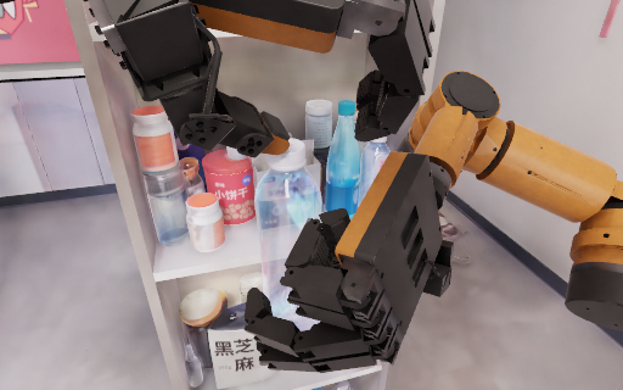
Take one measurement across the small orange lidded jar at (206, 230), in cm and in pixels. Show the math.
Real size ≈ 5.6 cm
Opposite edges: (189, 234), (223, 228)
Apparent size = √((223 - 189)² + (234 - 228)²) = 35 px
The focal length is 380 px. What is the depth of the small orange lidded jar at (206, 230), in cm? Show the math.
Distance from the camera = focal length · real size / apparent size = 380 · 5.6 / 35 = 60.8 cm
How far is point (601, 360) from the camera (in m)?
1.48
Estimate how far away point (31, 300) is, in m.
1.74
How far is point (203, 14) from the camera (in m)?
0.19
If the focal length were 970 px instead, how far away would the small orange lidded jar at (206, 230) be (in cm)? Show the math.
Distance from the camera = focal length · real size / apparent size = 970 · 5.6 / 35 = 155.2 cm
